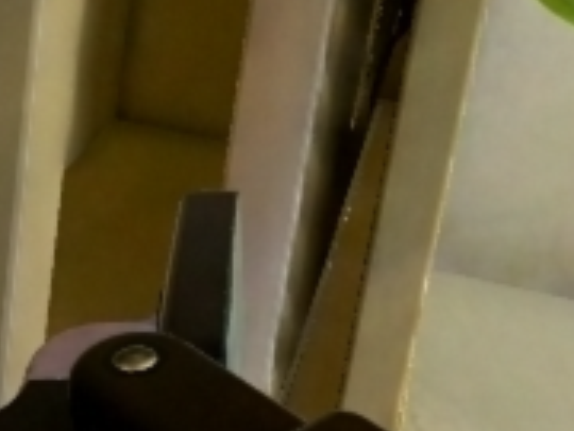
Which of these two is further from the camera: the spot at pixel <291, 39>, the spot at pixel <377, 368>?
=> Comparing how far the spot at pixel <291, 39> and the spot at pixel <377, 368> are from the camera, the farther is the spot at pixel <377, 368>.
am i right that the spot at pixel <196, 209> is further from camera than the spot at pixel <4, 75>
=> no
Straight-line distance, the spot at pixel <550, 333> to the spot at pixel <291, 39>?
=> A string stretched from the spot at pixel <550, 333> to the spot at pixel <291, 39> would measure 0.594 meters.
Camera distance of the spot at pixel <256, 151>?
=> The camera depth at the spot at pixel <256, 151> is 0.345 meters.
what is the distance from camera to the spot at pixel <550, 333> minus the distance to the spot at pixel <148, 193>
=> Behind the spot at pixel <148, 193>, at a greater camera distance, sits the spot at pixel <550, 333>, by 0.262 meters.
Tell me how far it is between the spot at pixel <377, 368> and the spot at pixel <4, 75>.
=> In the real scene, the spot at pixel <377, 368> and the spot at pixel <4, 75> are separated by 0.234 meters, point to point.
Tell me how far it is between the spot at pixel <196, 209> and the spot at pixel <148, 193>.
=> The spot at pixel <148, 193> lies at a distance from the spot at pixel <196, 209> of about 0.476 meters.
